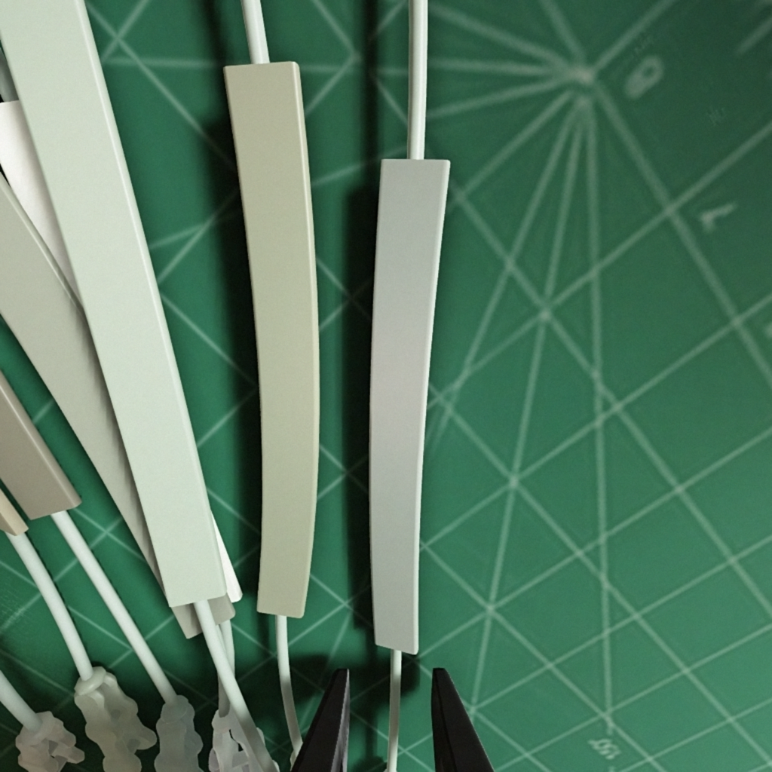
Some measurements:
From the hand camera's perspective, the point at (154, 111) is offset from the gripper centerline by 12.1 cm up.
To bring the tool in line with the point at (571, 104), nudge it right.
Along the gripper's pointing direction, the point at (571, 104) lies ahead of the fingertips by 0.5 cm.
